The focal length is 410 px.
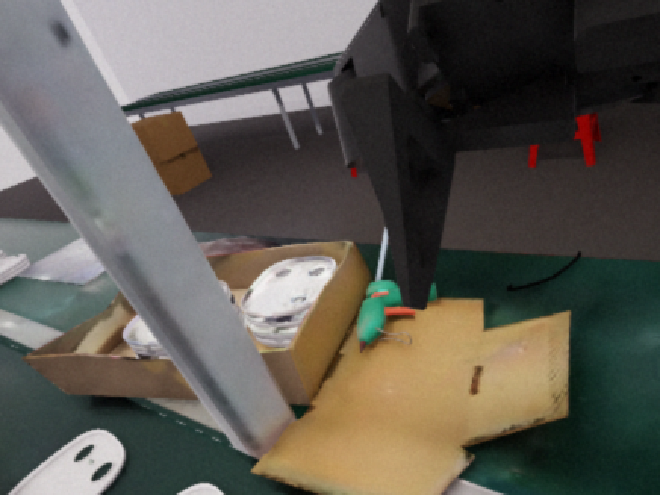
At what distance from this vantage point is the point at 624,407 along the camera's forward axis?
0.971 ft

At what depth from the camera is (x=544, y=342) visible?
0.340 meters

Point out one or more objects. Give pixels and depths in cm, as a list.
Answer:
- green glue gun [380,301]: 49.0 cm
- brown cardboard sheet [480,389]: 35.3 cm
- grey metal post [46,85]: 24.8 cm

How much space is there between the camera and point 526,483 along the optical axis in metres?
0.285

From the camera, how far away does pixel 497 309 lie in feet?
1.437

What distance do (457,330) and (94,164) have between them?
0.350 m

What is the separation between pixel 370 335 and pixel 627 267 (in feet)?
1.009

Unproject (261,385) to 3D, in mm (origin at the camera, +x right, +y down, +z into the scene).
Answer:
(-52, 121, 380)

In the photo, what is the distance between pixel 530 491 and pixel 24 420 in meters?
0.644

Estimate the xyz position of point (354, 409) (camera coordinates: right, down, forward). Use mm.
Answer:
(31, 154, 395)

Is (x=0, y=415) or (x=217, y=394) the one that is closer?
(x=217, y=394)

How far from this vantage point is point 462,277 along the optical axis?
1.663ft

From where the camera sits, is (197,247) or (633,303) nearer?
(197,247)

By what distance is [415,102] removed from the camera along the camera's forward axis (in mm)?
145

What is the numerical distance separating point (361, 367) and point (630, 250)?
1.550 metres

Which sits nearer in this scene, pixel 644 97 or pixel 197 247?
pixel 197 247

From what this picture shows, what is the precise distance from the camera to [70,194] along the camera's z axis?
276 millimetres

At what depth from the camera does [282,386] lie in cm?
42.7
